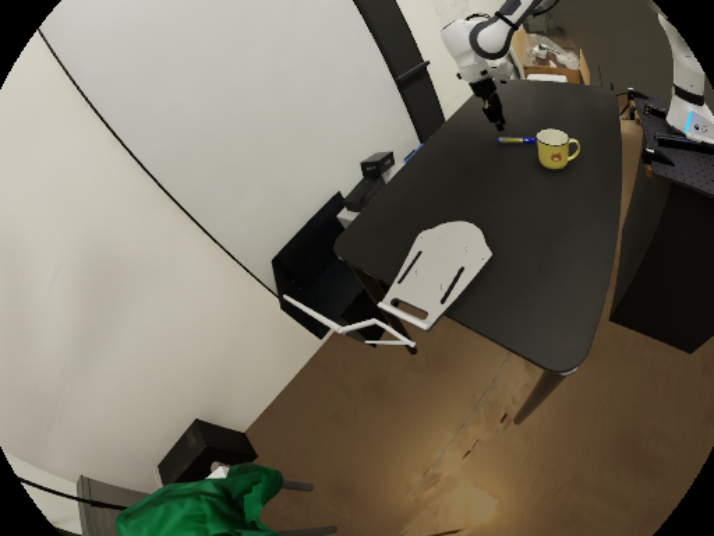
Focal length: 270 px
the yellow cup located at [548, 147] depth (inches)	21.0
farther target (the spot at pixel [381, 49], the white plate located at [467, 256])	spot at pixel [381, 49]
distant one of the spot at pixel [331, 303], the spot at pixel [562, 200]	spot at pixel [331, 303]
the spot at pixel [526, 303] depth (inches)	17.3
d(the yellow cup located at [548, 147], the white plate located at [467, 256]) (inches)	15.0
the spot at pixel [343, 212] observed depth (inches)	48.7
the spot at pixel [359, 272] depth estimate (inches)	33.2
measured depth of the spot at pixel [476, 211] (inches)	24.7
